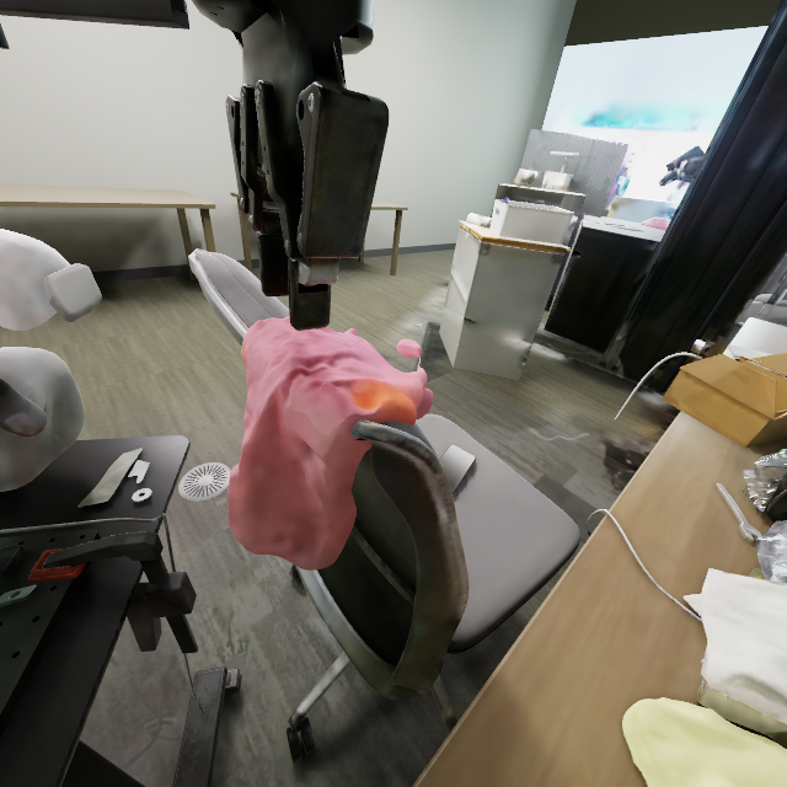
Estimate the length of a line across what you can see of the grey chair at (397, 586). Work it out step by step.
Physical span: about 81.1 cm
Edge pixels: (289, 744), (490, 451)
Apparent span = sqrt((490 - 289)^2 + (744 - 451)^2) = 355 px
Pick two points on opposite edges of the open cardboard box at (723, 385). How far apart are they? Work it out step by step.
Physical span: about 19.5 cm
Edge pixels: (723, 354), (725, 436)
Apparent span = sqrt((725 - 723)^2 + (436 - 354)^2) = 82 px
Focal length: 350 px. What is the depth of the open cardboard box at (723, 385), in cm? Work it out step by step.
Depth = focal length * physical span / apparent span = 350 * 19.5 / 82 = 83.2 cm
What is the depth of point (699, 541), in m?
0.57
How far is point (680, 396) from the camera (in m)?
0.91
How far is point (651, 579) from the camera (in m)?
0.50
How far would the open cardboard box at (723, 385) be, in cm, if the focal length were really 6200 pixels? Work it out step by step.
Depth = focal length * physical span / apparent span = 6200 * 19.5 / 82 = 1474.4 cm
